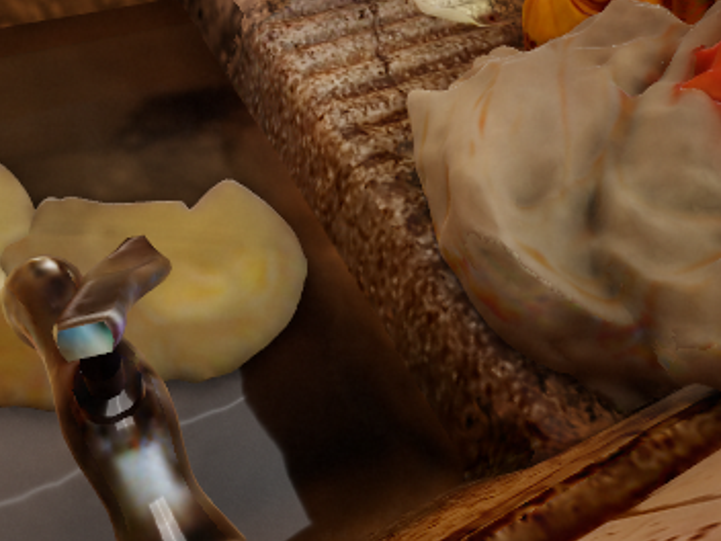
Prompt: Depth to the spot at pixel <664, 455>, please. Round it. Answer in a sentence.
Response: Relative to the camera, the spot at pixel <664, 455> sits at a depth of 25 centimetres.

Prompt: How far into the scene is the cream cloth at <527, 189>, counting from the camera? Round it. Answer in a sentence.
Response: The cream cloth at <527, 189> appears at a camera distance of 29 centimetres.

Prompt: Find which of the spot at pixel <181, 304> and the metal tap lever at <97, 328> lies farther from the camera. Answer in a sentence.
Response: Comparing how far the spot at pixel <181, 304> and the metal tap lever at <97, 328> are from the camera, the farther is the spot at pixel <181, 304>.

